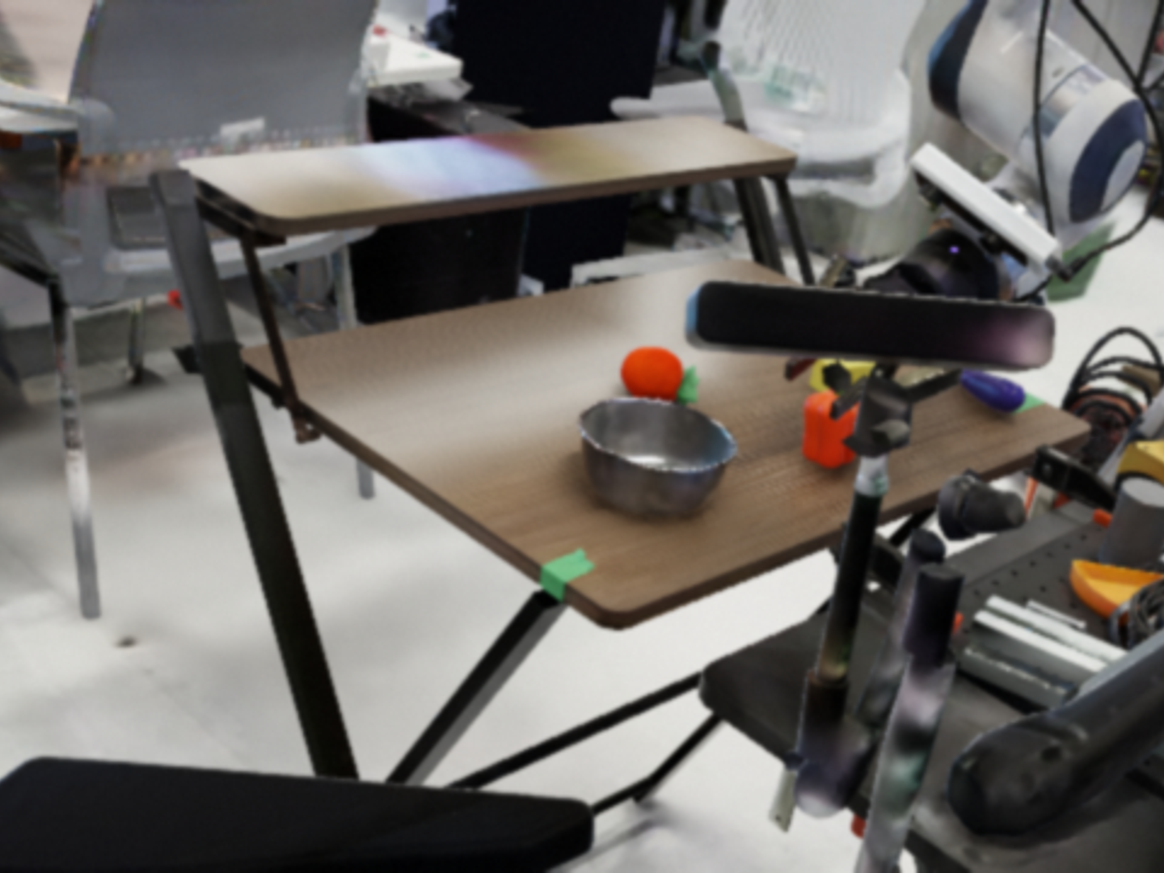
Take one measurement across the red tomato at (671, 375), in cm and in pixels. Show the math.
Actual span ~ 6.8 cm
Edges: (620, 367), (700, 380)
Span in pixels = sqrt((700 - 620)**2 + (380 - 367)**2) = 81 px
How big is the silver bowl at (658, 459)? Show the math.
Actual span ~ 11.1 cm
Edges: (582, 457), (734, 457)
Span in pixels = 734 - 582 = 152 px
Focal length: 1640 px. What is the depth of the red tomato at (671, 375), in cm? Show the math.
Depth = focal length * actual span / span in pixels = 1640 * 6.8 / 81 = 137.7 cm
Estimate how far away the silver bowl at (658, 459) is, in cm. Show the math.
Depth = focal length * actual span / span in pixels = 1640 * 11.1 / 152 = 119.8 cm
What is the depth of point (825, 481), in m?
1.300
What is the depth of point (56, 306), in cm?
202.6
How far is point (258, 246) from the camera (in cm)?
124.3
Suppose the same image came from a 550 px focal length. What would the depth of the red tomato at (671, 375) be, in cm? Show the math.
Depth = focal length * actual span / span in pixels = 550 * 6.8 / 81 = 46.2 cm
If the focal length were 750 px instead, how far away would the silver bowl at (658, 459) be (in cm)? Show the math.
Depth = focal length * actual span / span in pixels = 750 * 11.1 / 152 = 54.8 cm
